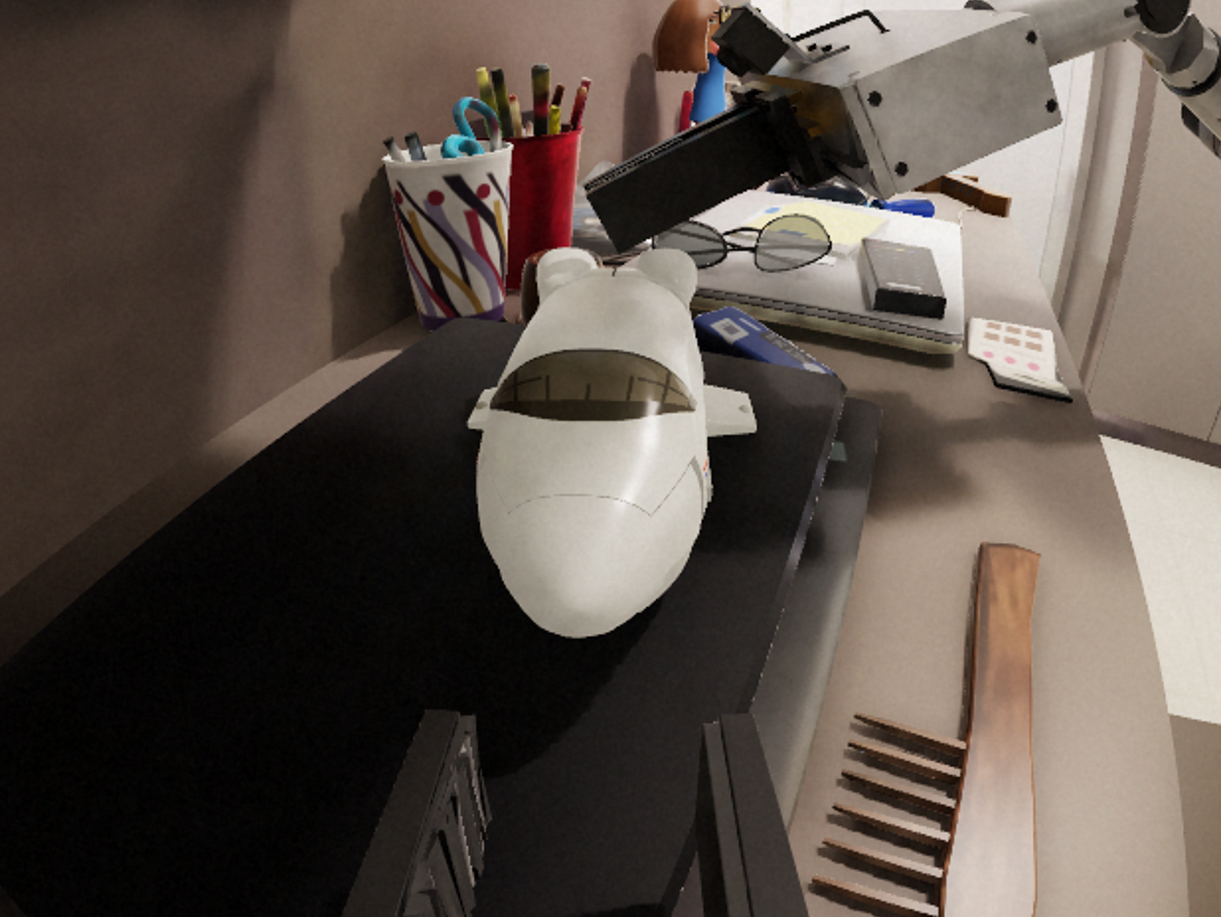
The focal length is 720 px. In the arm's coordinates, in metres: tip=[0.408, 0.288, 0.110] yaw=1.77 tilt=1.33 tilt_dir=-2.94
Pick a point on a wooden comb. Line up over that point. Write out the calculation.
Wooden comb: pixel (1002, 805)
Spot straight below the gripper: (596, 858)
Offset right in the picture ≈ 0.115 m
Offset up in the picture ≈ 0.015 m
Picture right, in the arm's axes = (cos(yaw), sin(yaw)) = (cos(1.77), sin(1.77)) = (-0.198, 0.980)
Picture up, in the arm's axes = (-sin(yaw), cos(yaw)) = (-0.980, -0.198)
Move = offset right * picture right + offset up * picture up = 0.115 * (-0.198, 0.980) + 0.015 * (-0.980, -0.198) = (-0.037, 0.110) m
New position = tip + move = (0.408, 0.288) + (-0.037, 0.110) = (0.371, 0.398) m
Length of the move = sqrt((-0.037)^2 + 0.110^2) = 0.116 m
Lined up already (within 0.02 m)? 0.116 >= 0.02, so no
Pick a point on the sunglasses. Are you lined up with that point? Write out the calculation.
Sunglasses: pixel (700, 242)
Spot straight below the gripper: (596, 858)
Offset right in the picture ≈ 0.059 m
Offset up in the picture ≈ 0.435 m
Picture right, in the arm's axes = (cos(yaw), sin(yaw)) = (cos(1.77), sin(1.77)) = (-0.198, 0.980)
Picture up, in the arm's axes = (-sin(yaw), cos(yaw)) = (-0.980, -0.198)
Move = offset right * picture right + offset up * picture up = 0.059 * (-0.198, 0.980) + 0.435 * (-0.980, -0.198) = (-0.438, -0.028) m
New position = tip + move = (0.408, 0.288) + (-0.438, -0.028) = (-0.030, 0.260) m
Length of the move = sqrt((-0.438)^2 + (-0.028)^2) = 0.439 m
Lined up (within 0.02 m)? 0.439 >= 0.02, so no
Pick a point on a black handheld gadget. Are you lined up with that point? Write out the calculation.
Black handheld gadget: pixel (890, 287)
Spot straight below the gripper: (596, 858)
Offset right in the picture ≈ 0.178 m
Offset up in the picture ≈ 0.357 m
Picture right, in the arm's axes = (cos(yaw), sin(yaw)) = (cos(1.77), sin(1.77)) = (-0.198, 0.980)
Picture up, in the arm's axes = (-sin(yaw), cos(yaw)) = (-0.980, -0.198)
Move = offset right * picture right + offset up * picture up = 0.178 * (-0.198, 0.980) + 0.357 * (-0.980, -0.198) = (-0.385, 0.104) m
New position = tip + move = (0.408, 0.288) + (-0.385, 0.104) = (0.023, 0.392) m
Length of the move = sqrt((-0.385)^2 + 0.104^2) = 0.399 m
Lined up (within 0.02 m)? 0.399 >= 0.02, so no
